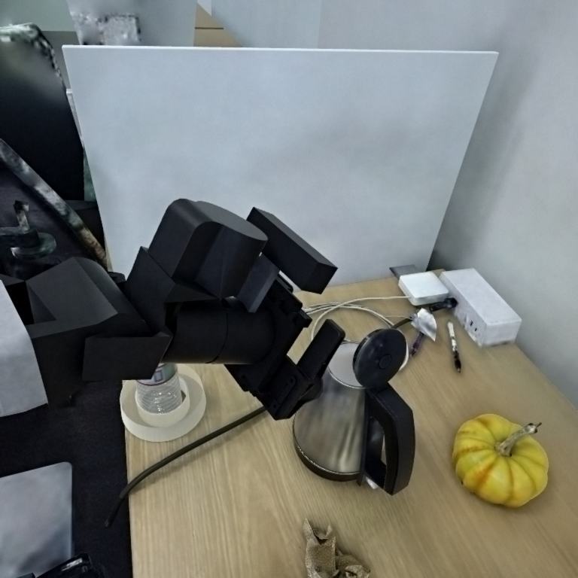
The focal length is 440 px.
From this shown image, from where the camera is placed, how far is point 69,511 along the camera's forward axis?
0.626 meters

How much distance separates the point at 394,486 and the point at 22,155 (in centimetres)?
148.0

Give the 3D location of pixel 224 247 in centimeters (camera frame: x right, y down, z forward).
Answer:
(-4.3, -2.7, 29.6)

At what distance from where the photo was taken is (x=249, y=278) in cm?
37.0

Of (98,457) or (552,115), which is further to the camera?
(98,457)

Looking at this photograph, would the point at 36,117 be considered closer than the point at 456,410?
No

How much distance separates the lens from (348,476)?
623mm

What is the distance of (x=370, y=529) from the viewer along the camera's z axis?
1.945 ft

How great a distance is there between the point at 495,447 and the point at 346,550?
0.252 meters

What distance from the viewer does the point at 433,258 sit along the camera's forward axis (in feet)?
4.120

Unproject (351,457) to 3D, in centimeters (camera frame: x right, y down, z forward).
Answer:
(8.4, 22.8, 60.0)

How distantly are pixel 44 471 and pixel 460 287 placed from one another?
81.1 centimetres

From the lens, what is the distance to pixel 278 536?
1.895ft

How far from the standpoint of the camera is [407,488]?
0.640 metres

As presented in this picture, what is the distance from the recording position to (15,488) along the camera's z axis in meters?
0.643

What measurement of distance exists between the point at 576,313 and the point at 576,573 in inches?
18.14

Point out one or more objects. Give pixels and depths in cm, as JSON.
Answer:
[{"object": "black power cable", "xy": [141, 476], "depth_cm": 60.5}, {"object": "yellow pumpkin", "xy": [511, 452], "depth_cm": 62.7}, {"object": "crumpled brown paper", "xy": [324, 561], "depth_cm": 52.6}, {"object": "white power box", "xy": [499, 323], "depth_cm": 84.3}, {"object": "white charger brick", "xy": [427, 284], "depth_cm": 95.6}]

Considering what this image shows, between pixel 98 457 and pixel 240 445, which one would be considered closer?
pixel 240 445
